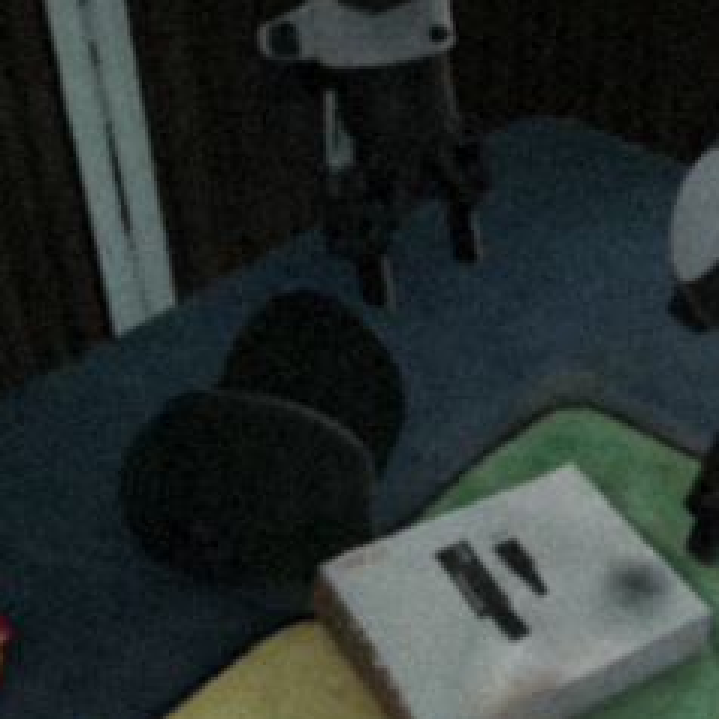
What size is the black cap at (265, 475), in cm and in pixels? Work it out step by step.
Real size: about 21.6 cm
Edges: (168, 570), (391, 353)
Size in the image = sqrt((391 - 168)^2 + (570 - 353)^2) = 311 px
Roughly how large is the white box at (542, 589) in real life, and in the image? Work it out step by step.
Real size: about 20.7 cm
Edges: (364, 685), (640, 537)
Size in the image = sqrt((640 - 364)^2 + (685 - 537)^2) = 313 px
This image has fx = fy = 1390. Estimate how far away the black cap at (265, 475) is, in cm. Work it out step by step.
Depth = focal length * real size / size in the image = 1390 * 21.6 / 311 = 96.5 cm
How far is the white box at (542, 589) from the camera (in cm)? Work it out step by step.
Depth = focal length * real size / size in the image = 1390 * 20.7 / 313 = 91.9 cm
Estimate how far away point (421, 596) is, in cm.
89.9
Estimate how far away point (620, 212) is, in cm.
137.4
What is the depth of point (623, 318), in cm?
122.6
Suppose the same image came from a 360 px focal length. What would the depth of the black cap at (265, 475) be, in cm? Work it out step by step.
Depth = focal length * real size / size in the image = 360 * 21.6 / 311 = 25.0 cm
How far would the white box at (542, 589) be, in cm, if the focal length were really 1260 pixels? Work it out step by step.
Depth = focal length * real size / size in the image = 1260 * 20.7 / 313 = 83.3 cm
